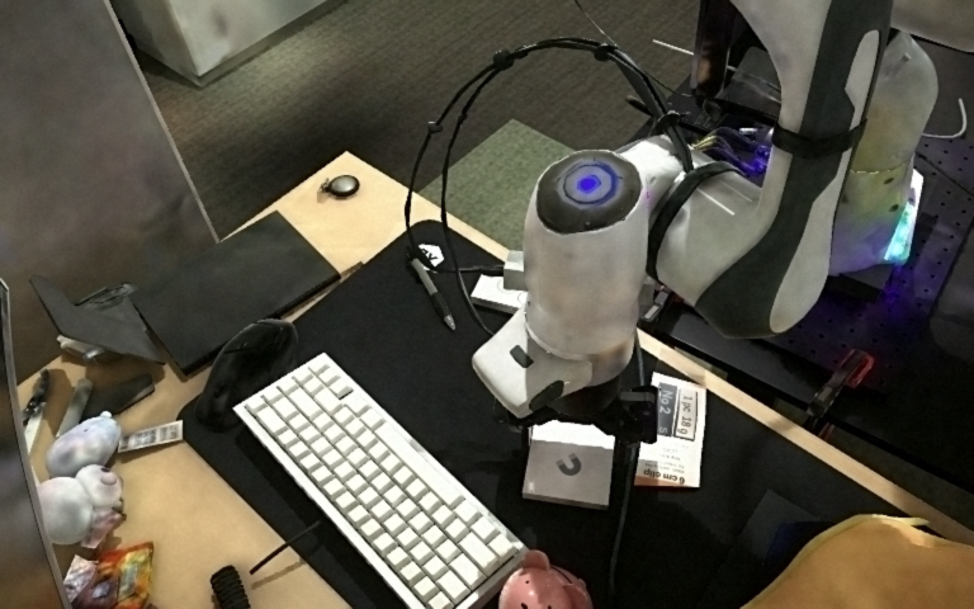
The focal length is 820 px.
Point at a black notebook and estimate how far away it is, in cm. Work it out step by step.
Pixel: (241, 275)
Opposite edges: (156, 336), (306, 240)
Size in the image = √((306 − 156)² + (336 − 240)²) = 178 px
Actual size ≈ 21.0 cm
Distance = focal length × actual size / size in the image = 820 × 21.0 / 178 = 96.7 cm
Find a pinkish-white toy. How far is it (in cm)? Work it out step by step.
Pixel: (88, 511)
Opposite edges: (76, 474), (98, 555)
Size in the image = √((98 − 76)² + (555 − 474)²) = 84 px
Actual size ≈ 8.2 cm
Distance = focal length × actual size / size in the image = 820 × 8.2 / 84 = 80.0 cm
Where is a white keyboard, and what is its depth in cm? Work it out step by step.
Pixel: (331, 425)
Opposite edges: (338, 528), (419, 444)
Size in the image = √((419 − 338)² + (528 − 444)²) = 117 px
Actual size ≈ 11.7 cm
Distance = focal length × actual size / size in the image = 820 × 11.7 / 117 = 82.0 cm
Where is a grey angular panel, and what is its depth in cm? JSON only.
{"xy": [105, 312], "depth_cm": 97.7}
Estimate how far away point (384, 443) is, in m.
0.823
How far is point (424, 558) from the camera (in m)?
0.738
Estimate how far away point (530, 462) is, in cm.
81.7
